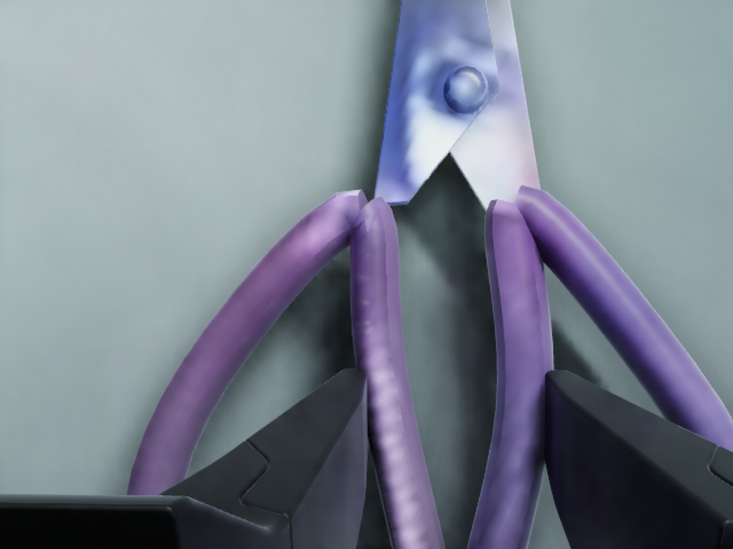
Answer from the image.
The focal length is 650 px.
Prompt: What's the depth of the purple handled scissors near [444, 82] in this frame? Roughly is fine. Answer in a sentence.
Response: From the lens, the purple handled scissors near [444, 82] is about 11 cm away.

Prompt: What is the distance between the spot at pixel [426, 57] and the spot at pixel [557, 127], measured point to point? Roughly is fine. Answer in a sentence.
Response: The spot at pixel [557, 127] lies at a distance from the spot at pixel [426, 57] of about 3 cm.

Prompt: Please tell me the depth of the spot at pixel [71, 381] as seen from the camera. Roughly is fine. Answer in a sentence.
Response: In camera coordinates, the spot at pixel [71, 381] has a depth of 13 cm.

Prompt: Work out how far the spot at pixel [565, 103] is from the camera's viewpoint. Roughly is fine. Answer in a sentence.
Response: Looking through the camera, the spot at pixel [565, 103] is about 13 cm away.

